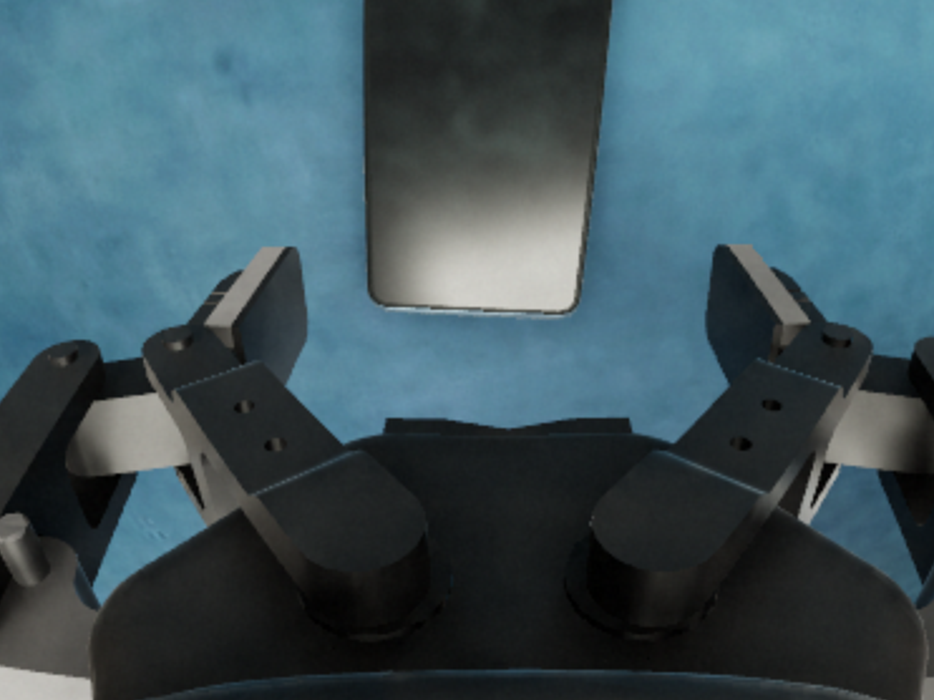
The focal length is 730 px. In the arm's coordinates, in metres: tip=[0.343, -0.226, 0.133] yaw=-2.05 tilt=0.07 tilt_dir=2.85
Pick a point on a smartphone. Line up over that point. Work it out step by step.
Smartphone: pixel (477, 175)
Spot straight below the gripper: (502, 160)
Gap right in the picture ≈ -0.008 m
Gap up in the picture ≈ -0.004 m
Picture right, in the arm's axes = (cos(yaw), sin(yaw)) = (cos(-2.05), sin(-2.05)) = (-0.461, -0.887)
Picture up, in the arm's axes = (-sin(yaw), cos(yaw)) = (0.887, -0.461)
Move = gap right * picture right + gap up * picture up = -0.008 * (-0.461, -0.887) + (-0.004) * (0.887, -0.461) = (0.000, 0.009) m
Target = tip + move = (0.343, -0.226) + (0.000, 0.009) = (0.343, -0.217) m
Distance to move = sqrt(0.000^2 + 0.009^2) = 0.009 m
Lined up before moving (within 0.02 m)? 0.009 < 0.02, so yes
